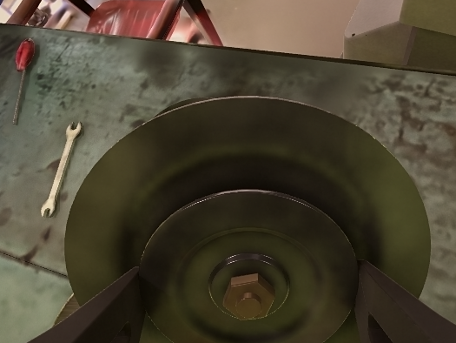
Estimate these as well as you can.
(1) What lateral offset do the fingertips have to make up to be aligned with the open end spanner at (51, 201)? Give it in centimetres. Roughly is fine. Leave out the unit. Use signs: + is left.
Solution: 18
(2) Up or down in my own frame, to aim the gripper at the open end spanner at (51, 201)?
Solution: down
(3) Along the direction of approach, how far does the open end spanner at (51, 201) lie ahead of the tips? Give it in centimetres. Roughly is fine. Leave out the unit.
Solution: 18
